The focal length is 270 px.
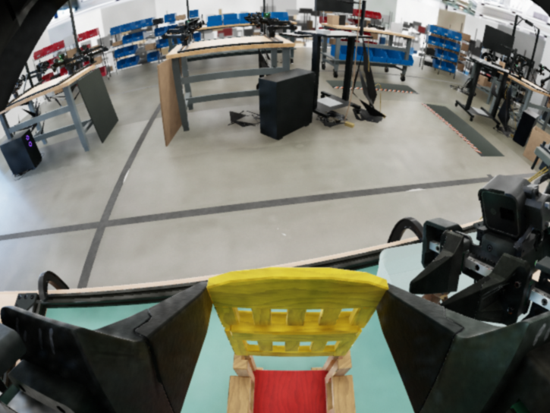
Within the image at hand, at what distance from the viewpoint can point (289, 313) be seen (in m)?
0.11

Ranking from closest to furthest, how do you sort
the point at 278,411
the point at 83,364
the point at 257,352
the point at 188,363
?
the point at 83,364
the point at 188,363
the point at 257,352
the point at 278,411

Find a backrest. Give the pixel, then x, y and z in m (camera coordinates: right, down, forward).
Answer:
(315,289), at (0.015, 0.030, 0.094)

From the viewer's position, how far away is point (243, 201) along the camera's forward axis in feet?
6.11

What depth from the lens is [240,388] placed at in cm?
17.0

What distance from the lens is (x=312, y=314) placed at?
0.12 metres

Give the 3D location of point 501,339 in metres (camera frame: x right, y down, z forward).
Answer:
(0.048, 0.028, 0.038)

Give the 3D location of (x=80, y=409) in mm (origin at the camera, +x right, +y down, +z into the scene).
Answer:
(-39, 40, 33)

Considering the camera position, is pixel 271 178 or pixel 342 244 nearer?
pixel 342 244

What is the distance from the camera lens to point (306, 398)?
7.55 inches

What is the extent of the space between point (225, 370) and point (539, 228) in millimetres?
385

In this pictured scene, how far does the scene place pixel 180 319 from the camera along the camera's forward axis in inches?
2.94

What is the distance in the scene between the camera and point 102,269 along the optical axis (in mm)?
1417

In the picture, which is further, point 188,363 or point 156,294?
point 156,294

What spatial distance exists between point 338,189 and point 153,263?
1356 millimetres

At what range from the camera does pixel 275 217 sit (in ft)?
5.71

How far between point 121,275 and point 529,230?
67.47 inches

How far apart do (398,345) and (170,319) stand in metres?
0.08
